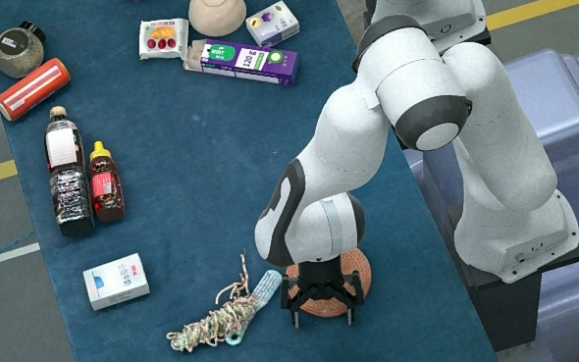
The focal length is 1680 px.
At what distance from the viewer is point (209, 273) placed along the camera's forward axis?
3082 mm

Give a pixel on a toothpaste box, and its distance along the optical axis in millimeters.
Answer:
[207, 59], 3270 millimeters

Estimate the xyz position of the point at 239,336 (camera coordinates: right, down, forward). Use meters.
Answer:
(-0.089, 0.277, 3.008)

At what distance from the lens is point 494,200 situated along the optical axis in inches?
111.61

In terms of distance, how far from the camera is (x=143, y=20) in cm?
337.9

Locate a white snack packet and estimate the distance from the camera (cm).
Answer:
(160, 36), 331.8 cm

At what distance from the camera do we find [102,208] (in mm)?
3109

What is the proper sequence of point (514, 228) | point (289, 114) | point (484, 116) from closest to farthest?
point (484, 116) → point (514, 228) → point (289, 114)

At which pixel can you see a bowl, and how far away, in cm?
(222,19), 331.5 cm

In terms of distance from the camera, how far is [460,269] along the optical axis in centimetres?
306.8

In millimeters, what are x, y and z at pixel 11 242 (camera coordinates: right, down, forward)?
(-658, 146, 3971)

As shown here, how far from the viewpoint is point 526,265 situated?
3.009 meters

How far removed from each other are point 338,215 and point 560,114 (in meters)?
0.613

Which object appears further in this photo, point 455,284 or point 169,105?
point 169,105

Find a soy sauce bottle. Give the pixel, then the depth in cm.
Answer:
[72, 224], 309.9 cm

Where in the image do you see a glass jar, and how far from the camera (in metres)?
[23,52], 3.279 metres

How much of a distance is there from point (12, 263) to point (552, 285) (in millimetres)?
1299

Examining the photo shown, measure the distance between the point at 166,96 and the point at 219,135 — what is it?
0.143 meters

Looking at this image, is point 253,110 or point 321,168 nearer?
point 321,168

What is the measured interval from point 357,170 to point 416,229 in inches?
22.41

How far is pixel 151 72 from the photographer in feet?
10.874

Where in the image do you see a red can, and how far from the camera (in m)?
(26,97), 3.251 m

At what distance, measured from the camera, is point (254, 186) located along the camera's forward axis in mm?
3165
